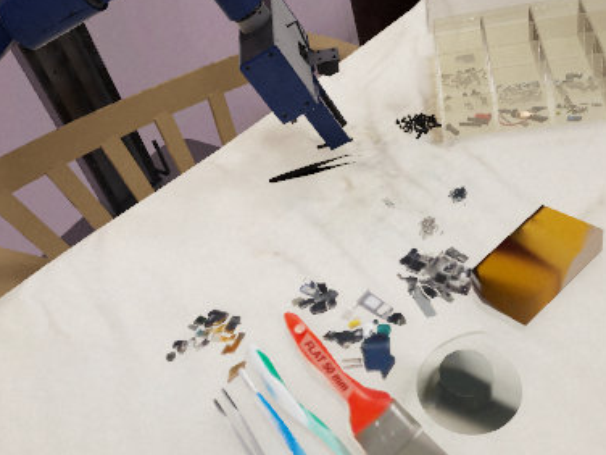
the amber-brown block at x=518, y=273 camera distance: 57 centimetres
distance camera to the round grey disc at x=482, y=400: 52 centimetres
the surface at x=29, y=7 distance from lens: 59 centimetres
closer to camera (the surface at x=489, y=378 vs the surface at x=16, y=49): The surface at x=489, y=378
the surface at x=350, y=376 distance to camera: 56 centimetres
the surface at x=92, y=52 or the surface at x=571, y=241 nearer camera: The surface at x=571, y=241
